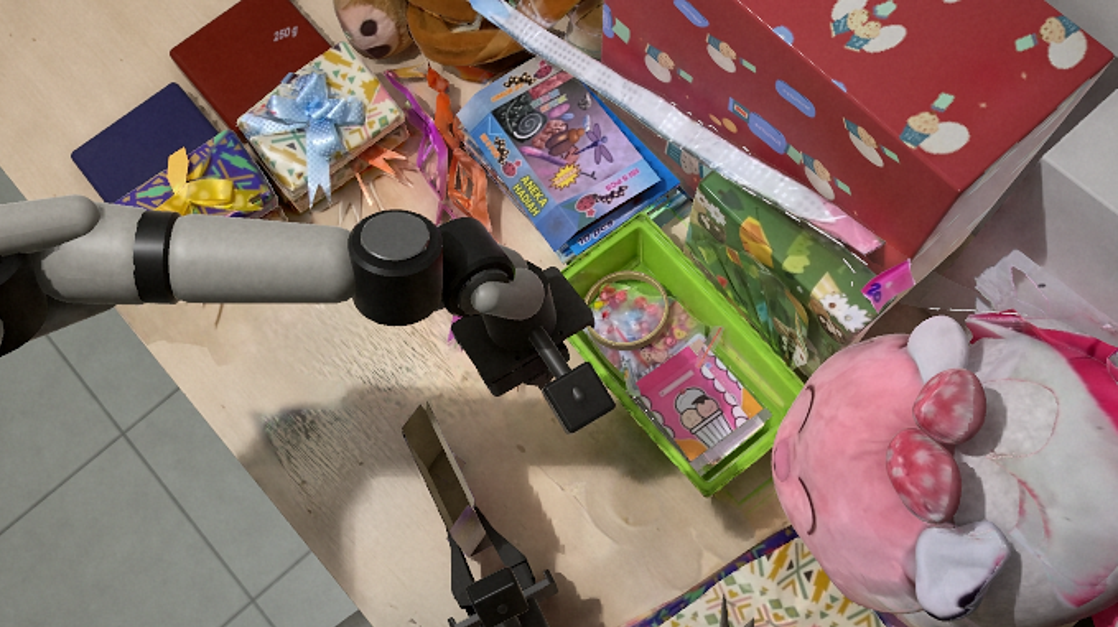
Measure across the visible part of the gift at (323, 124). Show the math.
Real size ≈ 15.0 cm
Endpoints: (271, 171), (377, 78)
Size in the image = √((377 - 271)² + (171 - 78)²) = 141 px
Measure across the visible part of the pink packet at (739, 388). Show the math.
Real size ≈ 8.5 cm
Endpoints: (712, 353), (765, 421)
Size in the image = √((765 - 712)² + (421 - 353)²) = 86 px
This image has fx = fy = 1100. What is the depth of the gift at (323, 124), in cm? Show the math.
Depth = focal length × real size / size in the image = 1100 × 15.0 / 141 = 117.0 cm
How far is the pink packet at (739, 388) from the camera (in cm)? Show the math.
Depth = focal length × real size / size in the image = 1100 × 8.5 / 86 = 108.7 cm
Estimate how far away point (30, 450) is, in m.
2.01
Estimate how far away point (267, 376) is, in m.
1.17
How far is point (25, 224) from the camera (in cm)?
70.2
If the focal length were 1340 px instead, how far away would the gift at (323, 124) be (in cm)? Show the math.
Depth = focal length × real size / size in the image = 1340 × 15.0 / 141 = 142.6 cm
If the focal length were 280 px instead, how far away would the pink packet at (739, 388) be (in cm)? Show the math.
Depth = focal length × real size / size in the image = 280 × 8.5 / 86 = 27.7 cm
